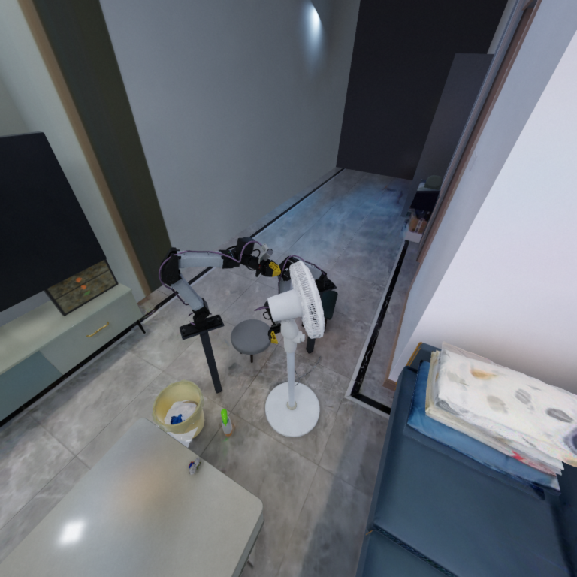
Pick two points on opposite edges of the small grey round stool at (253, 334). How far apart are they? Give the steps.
Real span ≈ 27.6 cm
Edges: (237, 350), (265, 323)
Span in the image = √((265 − 237)² + (350 − 323)²) = 39 px
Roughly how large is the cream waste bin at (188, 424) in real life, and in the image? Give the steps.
Real span ≈ 26.9 cm
Edges: (154, 401), (203, 412)
Span in the image = √((203 − 154)² + (412 − 401)²) = 50 px
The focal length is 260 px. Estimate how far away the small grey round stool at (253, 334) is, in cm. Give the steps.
Depth = focal length × real span ÷ span in the image = 260 × 27.6 ÷ 39 = 184.0 cm
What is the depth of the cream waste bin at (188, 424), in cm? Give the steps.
Depth = focal length × real span ÷ span in the image = 260 × 26.9 ÷ 50 = 139.9 cm
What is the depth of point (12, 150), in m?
1.147
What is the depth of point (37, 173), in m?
1.245
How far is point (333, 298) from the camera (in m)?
2.209
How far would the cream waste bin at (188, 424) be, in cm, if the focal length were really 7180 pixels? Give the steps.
Depth = focal length × real span ÷ span in the image = 7180 × 26.9 ÷ 50 = 3862.8 cm
